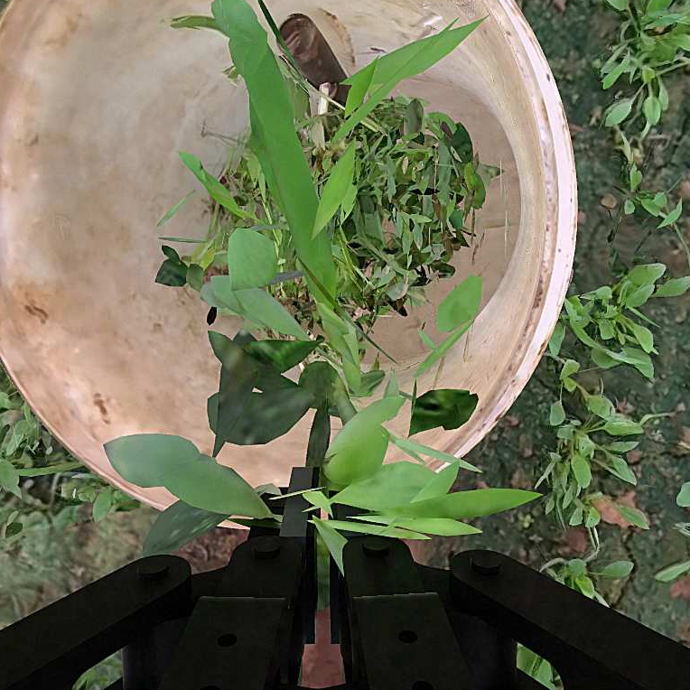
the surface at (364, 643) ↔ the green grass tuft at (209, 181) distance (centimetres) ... 36.5
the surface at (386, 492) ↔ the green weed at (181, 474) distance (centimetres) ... 4.2
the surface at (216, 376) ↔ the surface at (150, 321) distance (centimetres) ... 5.2
